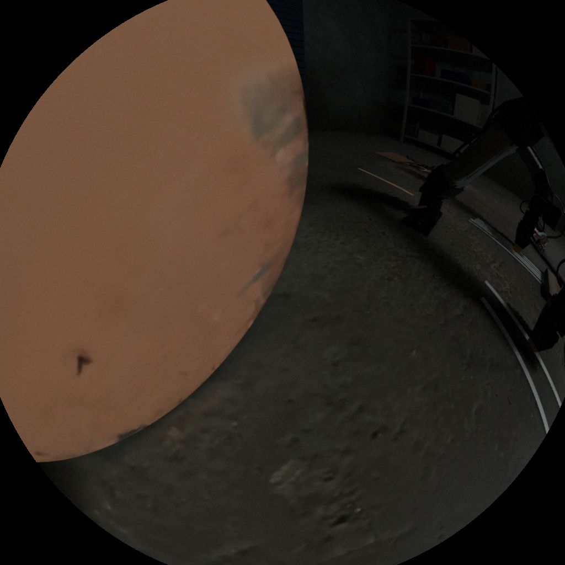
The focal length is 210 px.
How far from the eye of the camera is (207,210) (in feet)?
0.371

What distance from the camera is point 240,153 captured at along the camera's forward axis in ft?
0.353

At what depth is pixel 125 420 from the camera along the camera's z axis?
0.133 metres

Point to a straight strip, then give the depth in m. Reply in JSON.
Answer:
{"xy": [504, 331], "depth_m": 0.215}

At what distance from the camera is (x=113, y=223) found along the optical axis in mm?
75

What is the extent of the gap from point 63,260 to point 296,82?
0.576 ft

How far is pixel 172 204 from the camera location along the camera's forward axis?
0.095 meters

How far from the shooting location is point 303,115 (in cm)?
12.0

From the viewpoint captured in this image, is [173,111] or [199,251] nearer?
[173,111]

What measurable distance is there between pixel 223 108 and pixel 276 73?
4.8 cm

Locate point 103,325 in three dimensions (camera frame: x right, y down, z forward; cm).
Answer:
(-10.8, 2.6, 9.2)

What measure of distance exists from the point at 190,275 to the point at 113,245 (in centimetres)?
5.6

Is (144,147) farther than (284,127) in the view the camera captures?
No

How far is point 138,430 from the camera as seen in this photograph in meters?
0.152

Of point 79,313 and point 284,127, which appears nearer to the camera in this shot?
point 79,313

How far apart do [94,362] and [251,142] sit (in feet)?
0.578

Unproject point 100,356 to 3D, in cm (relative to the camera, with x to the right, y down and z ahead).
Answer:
(-12.1, 4.9, 9.6)

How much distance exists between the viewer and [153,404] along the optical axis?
6.18 inches
